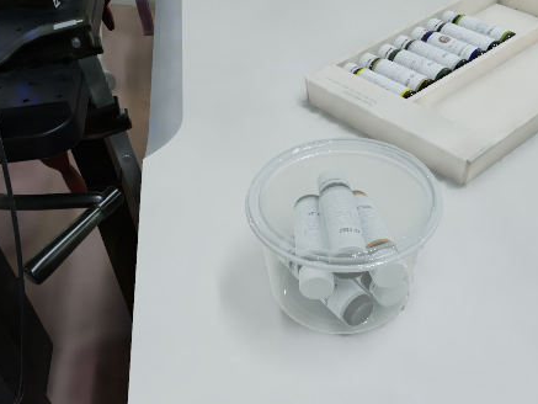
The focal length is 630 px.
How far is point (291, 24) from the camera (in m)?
0.710
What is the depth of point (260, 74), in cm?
64.2
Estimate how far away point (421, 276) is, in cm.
44.6
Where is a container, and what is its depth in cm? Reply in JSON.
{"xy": [305, 298], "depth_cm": 39.3}
